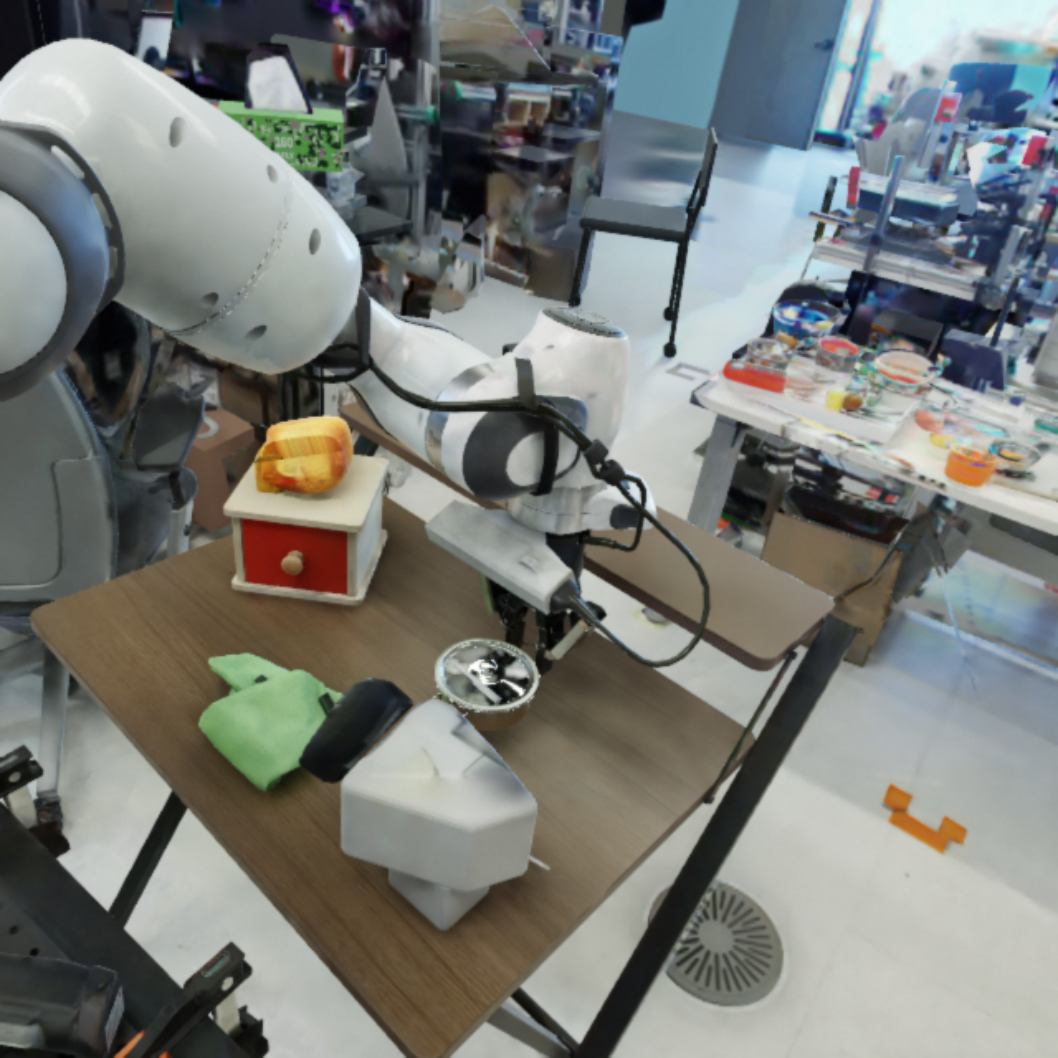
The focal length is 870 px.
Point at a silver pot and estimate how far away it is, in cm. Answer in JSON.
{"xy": [483, 723], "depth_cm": 78.6}
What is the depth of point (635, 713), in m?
0.890
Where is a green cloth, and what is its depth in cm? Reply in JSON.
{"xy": [271, 728], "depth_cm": 77.8}
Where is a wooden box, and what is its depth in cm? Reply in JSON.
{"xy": [291, 529], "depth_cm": 93.7}
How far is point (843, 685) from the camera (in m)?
2.037
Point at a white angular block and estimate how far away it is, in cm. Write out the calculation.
Pixel: (438, 781)
Edge pixels: (334, 706), (494, 884)
Size in the image = √((494 - 334)² + (884 - 706)²) = 239 px
Actual size ≈ 18.5 cm
Depth = focal length × actual size / size in the image = 870 × 18.5 / 239 = 67.3 cm
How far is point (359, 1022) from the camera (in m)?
1.289
